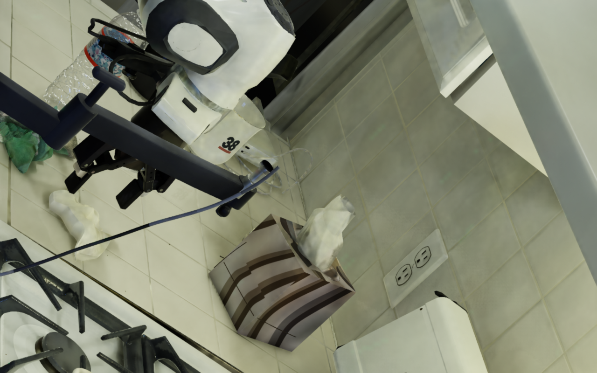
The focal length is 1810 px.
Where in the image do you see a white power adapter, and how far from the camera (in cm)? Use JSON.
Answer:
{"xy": [253, 153], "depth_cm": 281.1}

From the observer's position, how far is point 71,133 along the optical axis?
64.55 inches

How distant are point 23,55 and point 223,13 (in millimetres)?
523

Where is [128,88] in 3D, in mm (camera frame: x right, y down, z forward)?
(-253, -147, 2709)

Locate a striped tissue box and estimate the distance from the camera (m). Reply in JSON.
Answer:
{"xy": [272, 313], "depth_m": 2.379}

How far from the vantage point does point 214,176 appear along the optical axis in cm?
174.7

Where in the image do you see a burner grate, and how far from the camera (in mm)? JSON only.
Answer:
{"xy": [115, 325], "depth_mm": 2174}

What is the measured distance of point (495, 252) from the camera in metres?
2.41

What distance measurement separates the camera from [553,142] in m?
1.59

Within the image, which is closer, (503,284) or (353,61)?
(503,284)

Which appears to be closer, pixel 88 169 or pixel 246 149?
pixel 88 169

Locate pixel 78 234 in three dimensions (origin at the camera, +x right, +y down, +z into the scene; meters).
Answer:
(-0.271, 0.059, 2.231)

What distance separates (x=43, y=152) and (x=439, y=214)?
60.3cm

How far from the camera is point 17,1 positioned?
8.657 ft

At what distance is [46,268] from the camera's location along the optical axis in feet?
7.07

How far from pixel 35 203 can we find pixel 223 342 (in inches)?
12.14

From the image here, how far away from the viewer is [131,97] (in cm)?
269.2

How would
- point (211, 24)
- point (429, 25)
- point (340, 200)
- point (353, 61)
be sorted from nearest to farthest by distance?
point (211, 24), point (429, 25), point (340, 200), point (353, 61)

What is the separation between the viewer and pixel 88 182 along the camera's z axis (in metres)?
2.38

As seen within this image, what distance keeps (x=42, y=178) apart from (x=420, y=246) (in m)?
0.57
